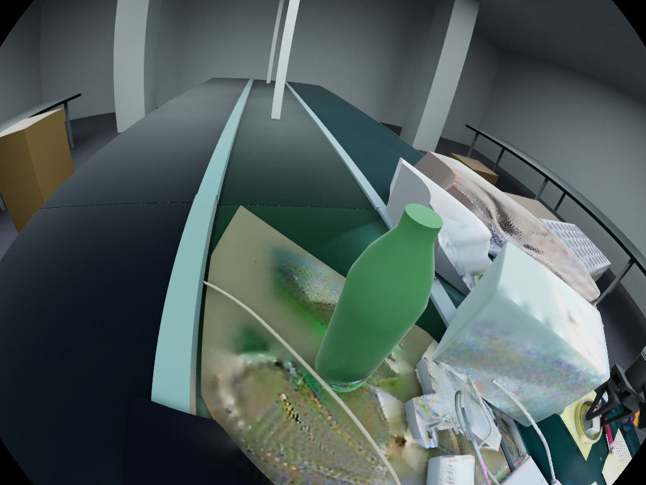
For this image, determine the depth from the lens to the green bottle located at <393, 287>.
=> 15.6 centimeters
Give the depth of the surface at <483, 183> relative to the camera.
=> 61.6 centimeters
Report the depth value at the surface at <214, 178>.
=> 55.1 centimeters
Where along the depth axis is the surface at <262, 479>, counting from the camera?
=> 15.9 centimeters
